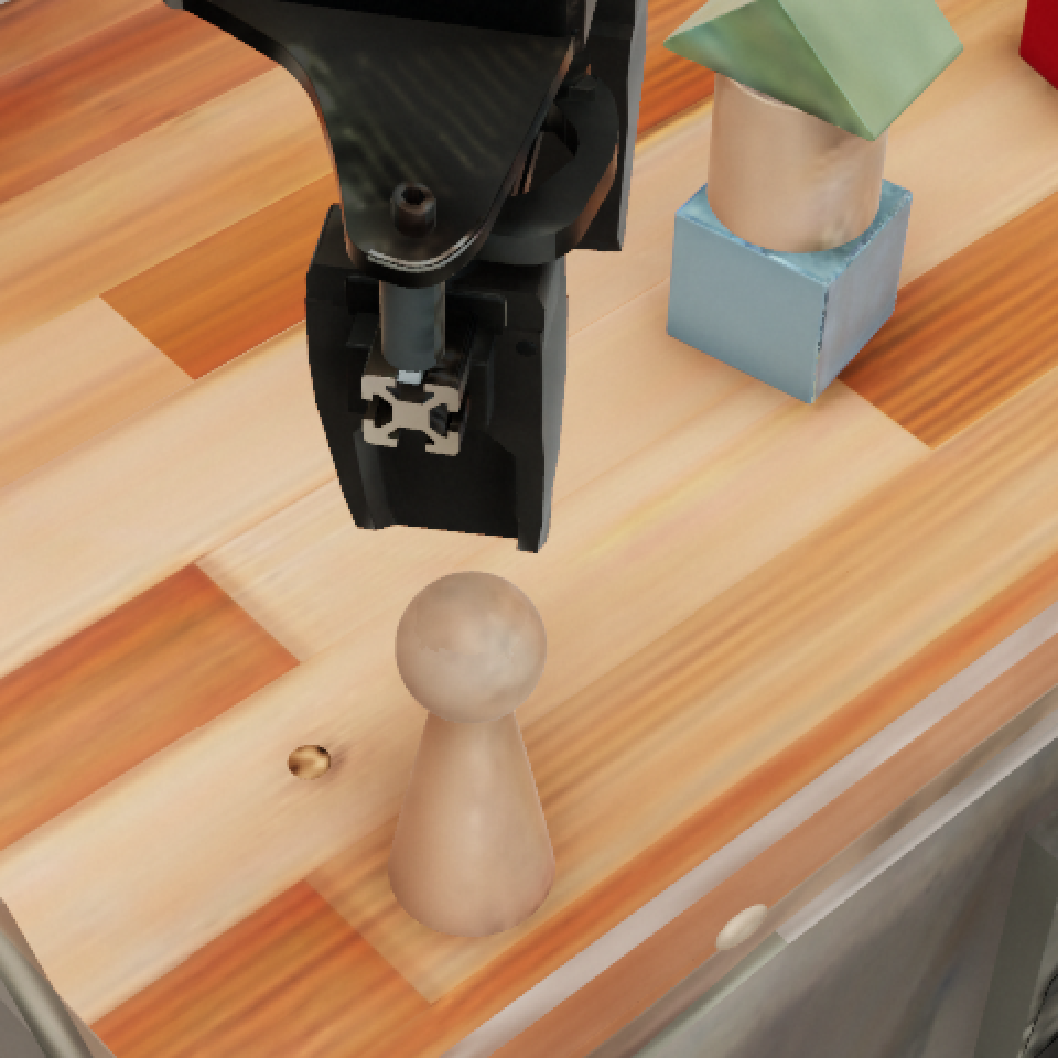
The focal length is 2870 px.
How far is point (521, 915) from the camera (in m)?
0.413
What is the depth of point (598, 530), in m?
0.468
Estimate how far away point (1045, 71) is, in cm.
55.1
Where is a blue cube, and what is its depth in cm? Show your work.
Location: (765, 338)
Edge pixels: (670, 277), (896, 294)
Size in pixels = √((896 − 670)² + (294 − 277)²) = 227 px
Physical size ≈ 4.1 cm
Distance from the camera = focal length × physical size ÷ size in pixels = 2870 × 4.1 ÷ 227 = 51.8 cm
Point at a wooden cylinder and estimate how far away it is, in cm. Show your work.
Location: (807, 201)
Edge pixels: (709, 150), (879, 203)
Size in pixels = √((879 − 709)² + (203 − 150)²) = 178 px
Physical size ≈ 3.0 cm
Distance from the camera = focal length × physical size ÷ size in pixels = 2870 × 3.0 ÷ 178 = 48.4 cm
